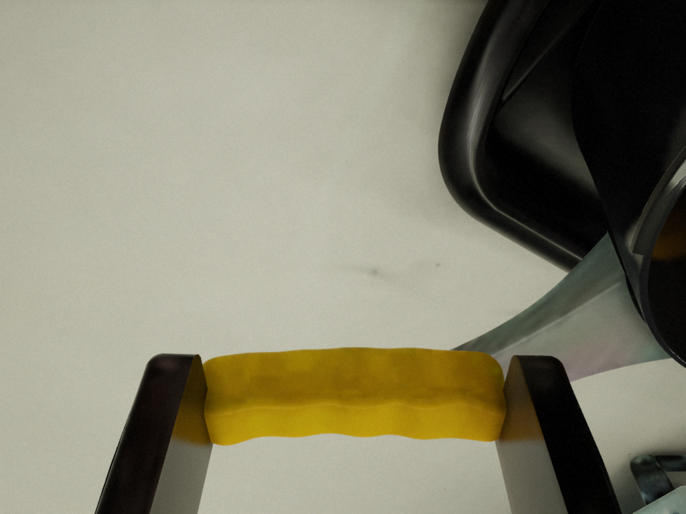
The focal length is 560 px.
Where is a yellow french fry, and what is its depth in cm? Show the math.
Position in the image: (321, 402)
Endpoints: (205, 397), (503, 392)
Apparent span = sqrt((503 - 205)^2 + (397 - 392)^2) = 298 px
Physical span: about 4.8 cm
Depth = focal length * physical span / apparent span = 560 * 4.8 / 298 = 9.0 cm
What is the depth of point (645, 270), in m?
0.12
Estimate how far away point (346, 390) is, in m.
0.09
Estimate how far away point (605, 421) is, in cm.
29.4
